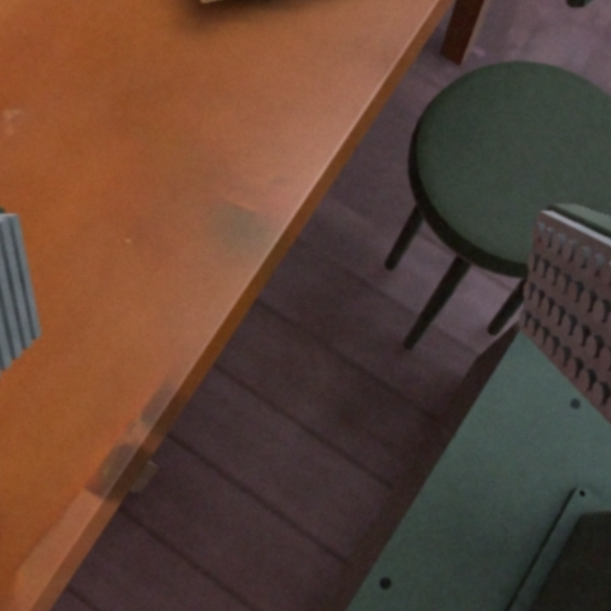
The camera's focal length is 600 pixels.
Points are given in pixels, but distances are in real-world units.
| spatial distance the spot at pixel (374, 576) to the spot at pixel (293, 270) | 596 mm. |
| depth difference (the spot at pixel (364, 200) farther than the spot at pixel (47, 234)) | 849 mm. |
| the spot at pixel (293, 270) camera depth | 1108 mm. |
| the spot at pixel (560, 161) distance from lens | 684 mm. |
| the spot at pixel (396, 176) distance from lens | 1180 mm. |
